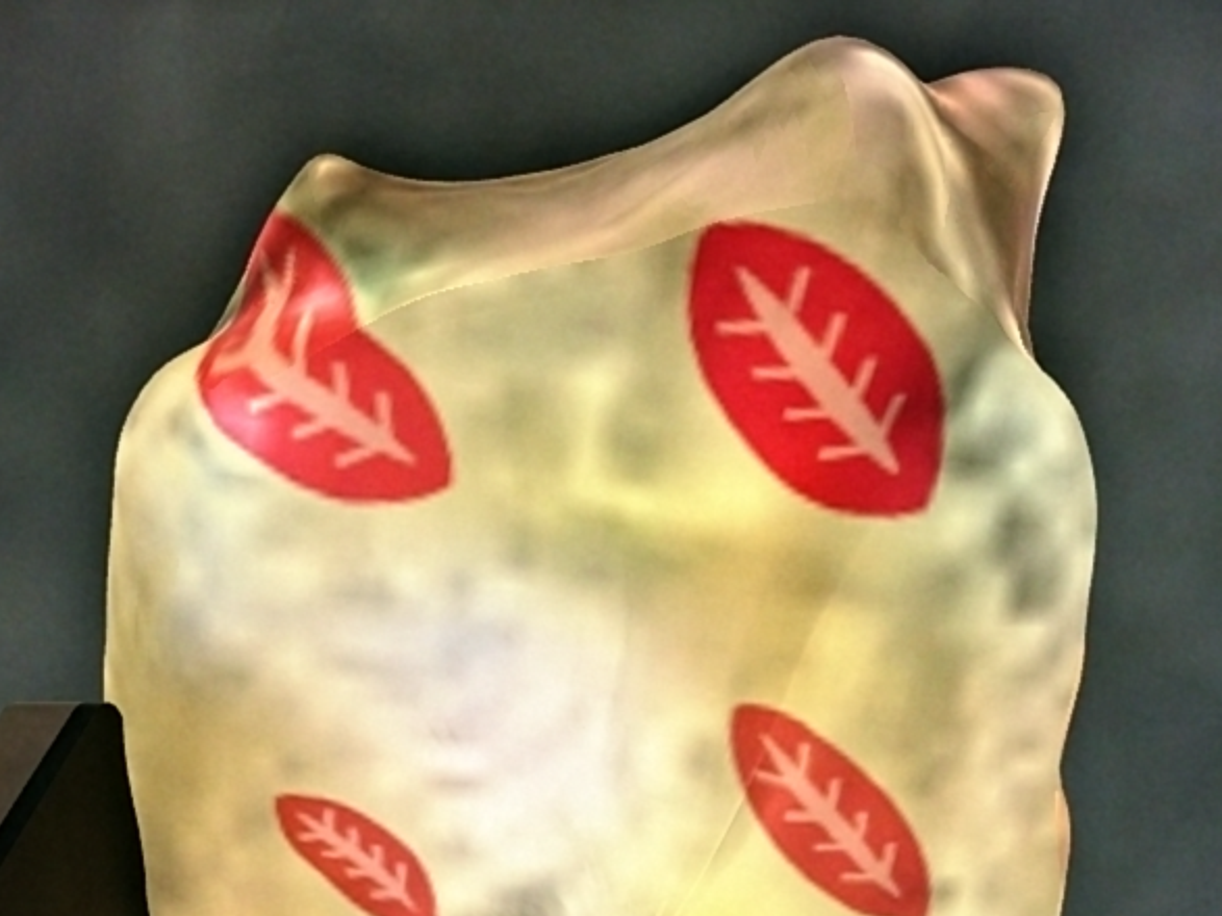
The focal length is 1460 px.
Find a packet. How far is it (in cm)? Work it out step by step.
Location: (496, 848)
Edge pixels: (106, 617), (1086, 617)
Size in the image = 1086 - 106 = 980 px
True size: about 6.9 cm
Distance = focal length * true size / size in the image = 1460 * 6.9 / 980 = 10.3 cm
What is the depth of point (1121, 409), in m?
0.12
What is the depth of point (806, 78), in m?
0.09
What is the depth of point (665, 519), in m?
0.10
